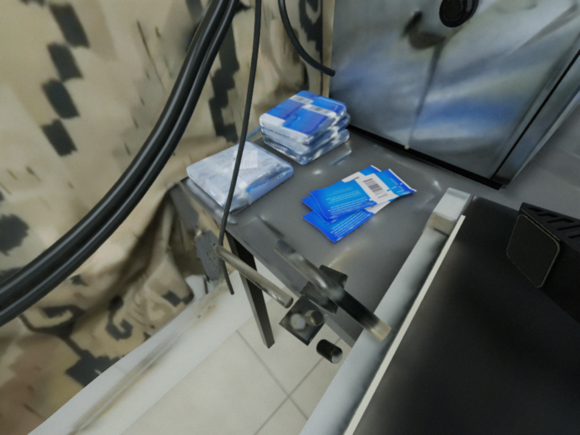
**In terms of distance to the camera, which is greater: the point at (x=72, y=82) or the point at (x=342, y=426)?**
The point at (x=72, y=82)

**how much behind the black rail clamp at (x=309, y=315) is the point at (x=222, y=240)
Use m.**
Roughly 0.157 m

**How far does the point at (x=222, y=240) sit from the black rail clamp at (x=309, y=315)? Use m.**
Roughly 0.183 m

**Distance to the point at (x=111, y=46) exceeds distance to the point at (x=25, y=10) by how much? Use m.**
Roughly 0.055 m

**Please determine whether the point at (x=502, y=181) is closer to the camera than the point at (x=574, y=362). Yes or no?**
No

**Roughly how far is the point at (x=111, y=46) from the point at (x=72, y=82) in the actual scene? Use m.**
Roughly 0.058 m

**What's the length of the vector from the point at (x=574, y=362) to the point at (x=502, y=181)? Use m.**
Roughly 0.264 m

